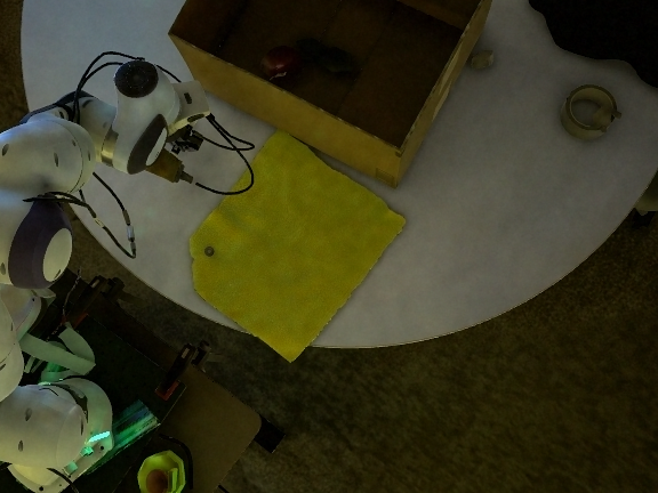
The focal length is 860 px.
Q1. Who's farther from the camera here, the lime-green container located at (155, 471) or point (522, 478)?
A1. point (522, 478)

Q2. Who's farther from the camera here, the yellow towel located at (307, 268) or point (17, 167)?
A2. the yellow towel located at (307, 268)

Q3. How far is point (644, 47) from where the picture was taken in meters? Roughly is fine.
A3. 1.6 m

Q4. Say the depth of point (197, 168). (in meters) Roughly is fine.
A4. 1.7 m

